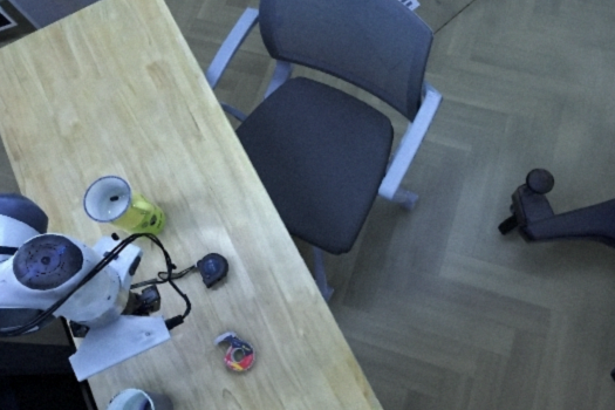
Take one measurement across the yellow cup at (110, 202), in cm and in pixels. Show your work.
Actual size ~ 12.0 cm
Opposite edges: (91, 184), (136, 226)
Size in pixels = sqrt((136 - 91)**2 + (226 - 184)**2) = 62 px
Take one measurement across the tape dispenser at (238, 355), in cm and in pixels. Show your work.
Actual size ~ 8.8 cm
Opposite edges: (227, 331), (246, 370)
Size in pixels = sqrt((246 - 227)**2 + (370 - 331)**2) = 43 px
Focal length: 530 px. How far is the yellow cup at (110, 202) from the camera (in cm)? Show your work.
Distance from the camera = focal length * actual size / size in pixels = 530 * 12.0 / 62 = 102.6 cm
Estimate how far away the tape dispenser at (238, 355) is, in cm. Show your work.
Distance from the camera = focal length * actual size / size in pixels = 530 * 8.8 / 43 = 108.5 cm
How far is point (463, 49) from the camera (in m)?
2.068
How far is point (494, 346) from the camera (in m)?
1.709
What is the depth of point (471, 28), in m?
2.096
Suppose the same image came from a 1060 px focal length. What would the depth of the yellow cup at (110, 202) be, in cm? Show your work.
Distance from the camera = focal length * actual size / size in pixels = 1060 * 12.0 / 62 = 205.2 cm
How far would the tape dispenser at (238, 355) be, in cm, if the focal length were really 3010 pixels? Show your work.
Distance from the camera = focal length * actual size / size in pixels = 3010 * 8.8 / 43 = 616.0 cm
